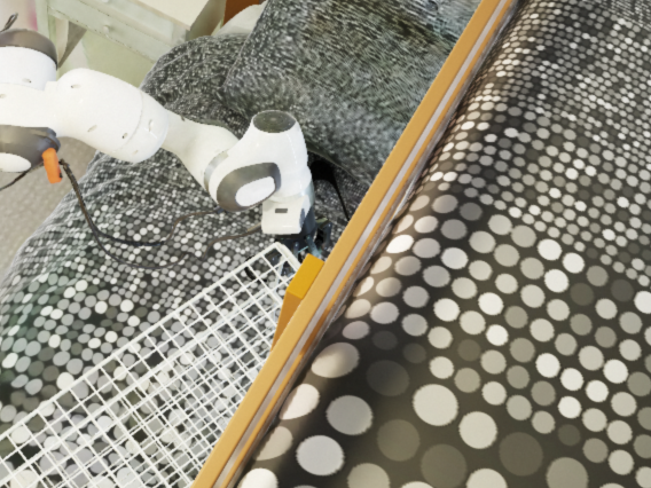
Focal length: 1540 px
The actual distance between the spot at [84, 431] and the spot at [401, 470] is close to 1.0 m.
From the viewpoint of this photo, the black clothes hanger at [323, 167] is 2.9 m away.
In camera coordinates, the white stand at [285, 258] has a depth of 2.3 m.
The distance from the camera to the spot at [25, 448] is 2.6 m.
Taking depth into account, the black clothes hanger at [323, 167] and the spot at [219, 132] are 0.4 m apart.
